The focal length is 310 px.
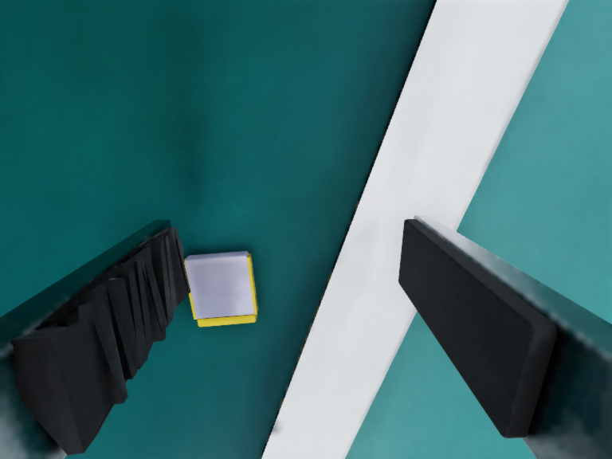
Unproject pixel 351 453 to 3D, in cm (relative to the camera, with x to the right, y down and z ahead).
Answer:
(2.1, 10.4, 14.5)

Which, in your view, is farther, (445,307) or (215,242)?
(215,242)

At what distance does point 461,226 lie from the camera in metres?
0.112

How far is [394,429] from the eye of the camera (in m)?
0.141

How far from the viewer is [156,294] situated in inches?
2.58

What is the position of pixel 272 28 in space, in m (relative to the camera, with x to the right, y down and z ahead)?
(-0.010, -0.059, 0.092)

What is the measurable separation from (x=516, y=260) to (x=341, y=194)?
7.1 cm

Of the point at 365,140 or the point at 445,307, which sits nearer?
the point at 445,307

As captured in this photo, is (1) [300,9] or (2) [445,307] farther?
(1) [300,9]

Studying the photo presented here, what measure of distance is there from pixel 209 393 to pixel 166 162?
3.78 inches

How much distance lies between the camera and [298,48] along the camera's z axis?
94mm

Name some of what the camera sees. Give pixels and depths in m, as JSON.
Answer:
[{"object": "small square block", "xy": [211, 296], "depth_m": 0.113}]

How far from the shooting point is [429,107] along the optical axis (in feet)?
0.321

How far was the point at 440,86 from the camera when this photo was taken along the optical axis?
9.6 centimetres

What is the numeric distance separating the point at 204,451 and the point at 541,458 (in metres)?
0.145

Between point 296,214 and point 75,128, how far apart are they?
0.075 meters

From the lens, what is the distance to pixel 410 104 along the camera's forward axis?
9.7 cm

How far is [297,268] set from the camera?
117mm
